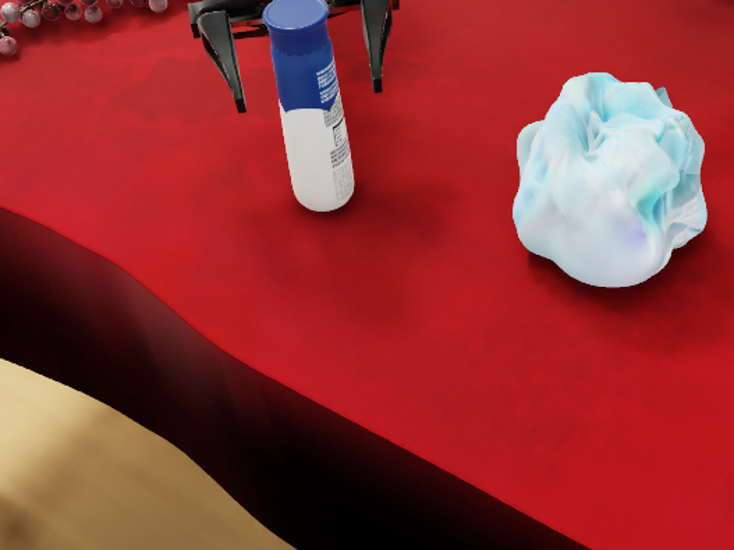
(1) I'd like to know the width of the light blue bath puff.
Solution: 13.4 cm
